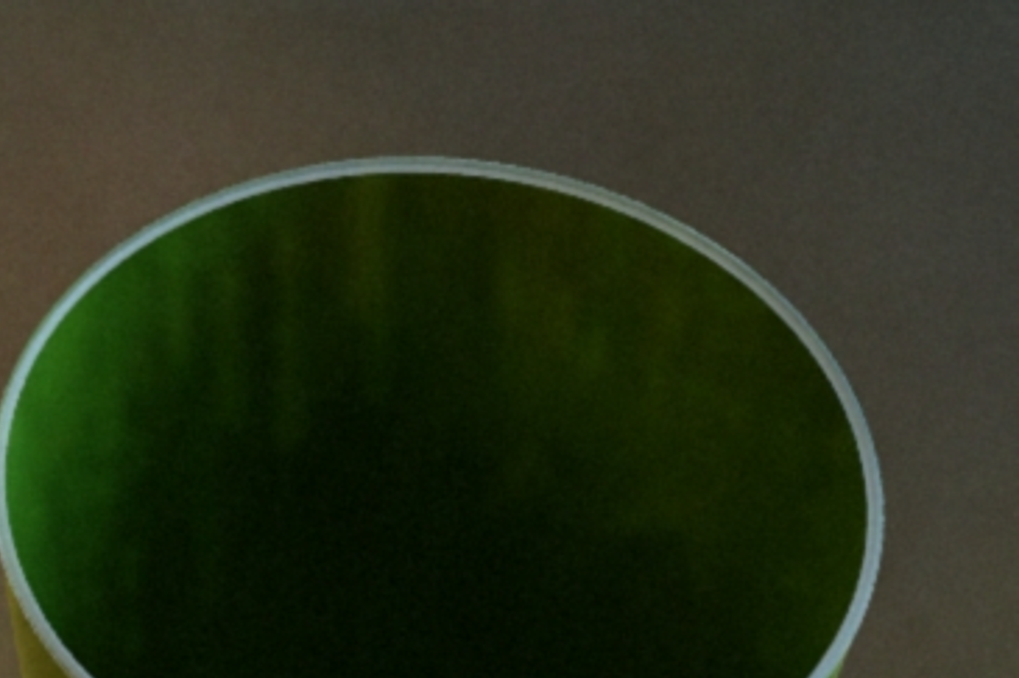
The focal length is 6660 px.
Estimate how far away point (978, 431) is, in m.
0.70
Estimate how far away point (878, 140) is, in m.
0.73
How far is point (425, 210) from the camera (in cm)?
60.9
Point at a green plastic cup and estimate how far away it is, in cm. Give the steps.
Position in the image: (570, 553)
Edge pixels: (6, 580), (876, 580)
Size in the image = 876 - 6 = 870 px
Physical size ≈ 7.8 cm
Distance = focal length · physical size / size in the image = 6660 · 7.8 / 870 = 59.7 cm
